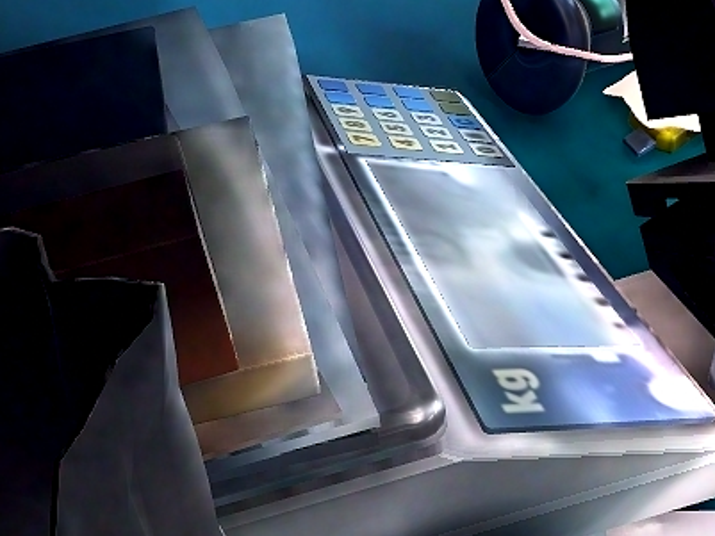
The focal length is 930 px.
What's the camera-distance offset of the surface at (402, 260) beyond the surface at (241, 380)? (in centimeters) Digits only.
11.2
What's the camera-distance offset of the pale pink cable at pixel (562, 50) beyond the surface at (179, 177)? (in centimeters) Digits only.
27.4
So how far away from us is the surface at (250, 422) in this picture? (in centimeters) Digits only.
26.8
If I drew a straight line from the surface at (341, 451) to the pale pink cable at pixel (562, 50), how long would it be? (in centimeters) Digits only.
32.7
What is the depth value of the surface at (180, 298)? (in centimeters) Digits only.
23.6
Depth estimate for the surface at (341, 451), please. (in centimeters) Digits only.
27.1
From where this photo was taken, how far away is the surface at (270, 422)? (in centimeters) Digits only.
26.7
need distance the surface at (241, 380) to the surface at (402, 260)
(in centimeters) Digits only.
12.8
